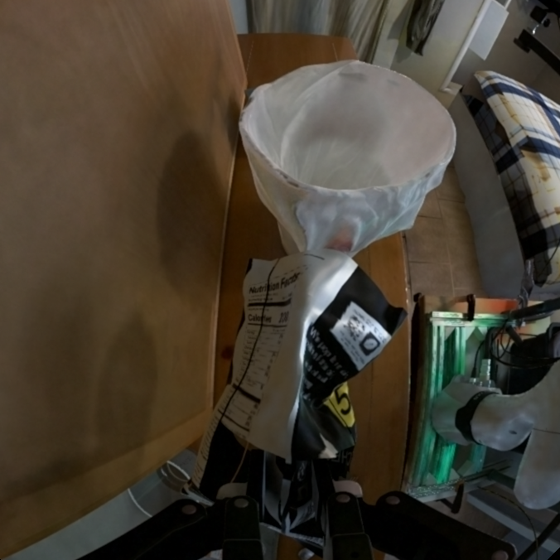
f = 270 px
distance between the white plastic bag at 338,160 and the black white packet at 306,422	41.3 centimeters
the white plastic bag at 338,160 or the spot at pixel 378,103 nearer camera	The spot at pixel 378,103
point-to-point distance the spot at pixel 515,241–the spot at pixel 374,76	146.7 centimeters
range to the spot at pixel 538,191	89.6 centimeters
